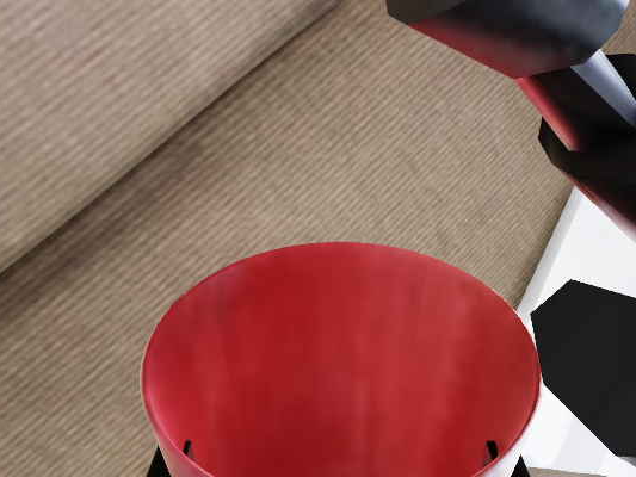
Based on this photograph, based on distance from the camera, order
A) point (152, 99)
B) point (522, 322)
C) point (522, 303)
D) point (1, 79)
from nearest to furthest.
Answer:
point (522, 322), point (1, 79), point (152, 99), point (522, 303)

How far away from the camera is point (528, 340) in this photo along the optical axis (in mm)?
119

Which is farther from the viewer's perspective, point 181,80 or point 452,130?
point 452,130

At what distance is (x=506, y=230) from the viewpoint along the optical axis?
298 mm

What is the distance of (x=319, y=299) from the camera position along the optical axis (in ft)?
0.520

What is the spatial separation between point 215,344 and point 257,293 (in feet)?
0.053

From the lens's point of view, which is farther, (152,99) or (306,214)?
(306,214)

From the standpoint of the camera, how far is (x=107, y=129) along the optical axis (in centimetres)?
19.4

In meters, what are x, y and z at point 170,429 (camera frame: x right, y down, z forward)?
(-0.030, 0.039, 0.122)

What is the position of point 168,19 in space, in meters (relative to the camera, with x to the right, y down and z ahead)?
(-0.048, -0.071, 0.191)

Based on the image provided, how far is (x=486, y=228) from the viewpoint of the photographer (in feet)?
0.950

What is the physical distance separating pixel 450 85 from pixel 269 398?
0.531 feet

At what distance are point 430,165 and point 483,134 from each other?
3.4 centimetres

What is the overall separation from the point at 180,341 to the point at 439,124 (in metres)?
0.169

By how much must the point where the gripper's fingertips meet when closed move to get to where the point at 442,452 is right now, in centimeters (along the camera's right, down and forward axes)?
(2.9, 0.6, 1.5)

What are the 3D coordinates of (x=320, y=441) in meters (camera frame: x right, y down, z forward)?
(0.001, 0.062, 0.178)

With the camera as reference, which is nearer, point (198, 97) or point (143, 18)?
point (143, 18)

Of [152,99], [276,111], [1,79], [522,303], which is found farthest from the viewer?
[522,303]

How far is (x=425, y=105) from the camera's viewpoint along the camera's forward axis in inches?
9.96

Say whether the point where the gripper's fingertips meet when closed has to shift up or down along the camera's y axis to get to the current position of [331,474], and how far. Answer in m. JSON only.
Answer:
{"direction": "down", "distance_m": 0.022}

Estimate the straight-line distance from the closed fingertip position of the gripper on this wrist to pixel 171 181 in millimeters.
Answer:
114

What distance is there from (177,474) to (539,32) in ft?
0.322

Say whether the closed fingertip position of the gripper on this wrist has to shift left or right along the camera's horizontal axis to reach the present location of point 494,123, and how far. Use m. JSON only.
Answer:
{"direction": "right", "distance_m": 0.078}

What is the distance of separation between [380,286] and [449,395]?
0.033 metres

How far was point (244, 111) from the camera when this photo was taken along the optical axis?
0.717 ft

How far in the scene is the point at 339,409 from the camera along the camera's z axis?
17.4 cm

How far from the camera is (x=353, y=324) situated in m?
0.162
